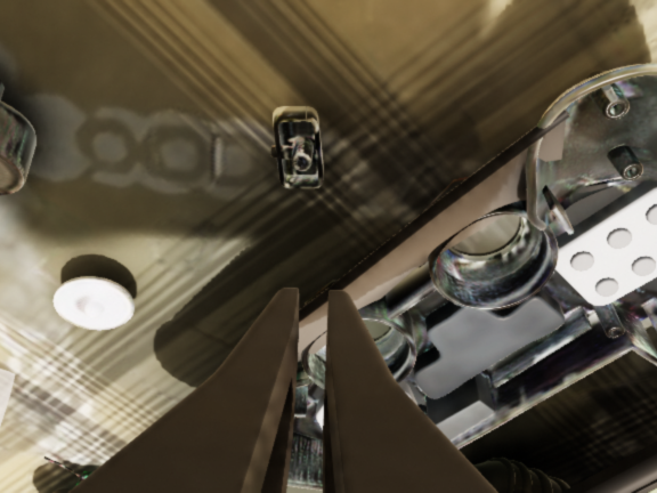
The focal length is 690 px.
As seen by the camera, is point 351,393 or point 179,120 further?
point 179,120

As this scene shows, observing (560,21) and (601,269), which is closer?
(560,21)

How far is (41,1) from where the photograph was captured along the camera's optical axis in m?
0.149

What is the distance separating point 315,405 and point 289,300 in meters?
0.113

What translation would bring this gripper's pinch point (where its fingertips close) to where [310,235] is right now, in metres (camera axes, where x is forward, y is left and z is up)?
(0.064, 0.002, 0.015)

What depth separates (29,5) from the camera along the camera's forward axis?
0.149 meters

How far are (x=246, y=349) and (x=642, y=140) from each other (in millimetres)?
101

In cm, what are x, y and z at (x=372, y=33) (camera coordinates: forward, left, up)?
(15.1, -1.0, 4.6)

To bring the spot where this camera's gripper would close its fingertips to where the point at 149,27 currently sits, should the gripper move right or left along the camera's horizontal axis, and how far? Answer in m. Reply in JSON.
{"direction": "left", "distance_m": 0.036}

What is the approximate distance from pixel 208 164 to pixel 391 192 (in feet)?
0.152

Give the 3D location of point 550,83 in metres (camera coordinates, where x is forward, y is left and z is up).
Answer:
(0.157, -0.050, 0.037)

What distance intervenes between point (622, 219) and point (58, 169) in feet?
0.452

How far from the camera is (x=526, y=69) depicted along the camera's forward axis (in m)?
0.155

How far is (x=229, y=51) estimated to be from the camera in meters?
0.154

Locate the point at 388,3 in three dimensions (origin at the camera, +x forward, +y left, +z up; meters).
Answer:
(0.147, -0.013, 0.051)

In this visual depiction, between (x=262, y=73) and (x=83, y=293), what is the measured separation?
0.077m

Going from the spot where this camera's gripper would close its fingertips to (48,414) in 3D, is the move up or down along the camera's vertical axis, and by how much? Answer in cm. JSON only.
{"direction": "down", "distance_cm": 4.4}

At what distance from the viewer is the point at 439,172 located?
0.171 metres

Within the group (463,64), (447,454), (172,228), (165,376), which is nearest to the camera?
(447,454)

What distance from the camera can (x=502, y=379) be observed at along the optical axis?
195mm

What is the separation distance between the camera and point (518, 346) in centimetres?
18.9

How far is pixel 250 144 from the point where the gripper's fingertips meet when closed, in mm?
63

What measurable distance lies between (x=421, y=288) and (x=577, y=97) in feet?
0.231

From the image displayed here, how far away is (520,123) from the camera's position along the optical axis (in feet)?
0.535

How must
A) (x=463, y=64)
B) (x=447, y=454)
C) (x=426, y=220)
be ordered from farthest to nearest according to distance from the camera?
1. (x=463, y=64)
2. (x=426, y=220)
3. (x=447, y=454)

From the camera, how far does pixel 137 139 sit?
0.550ft

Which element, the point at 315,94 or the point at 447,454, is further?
the point at 315,94
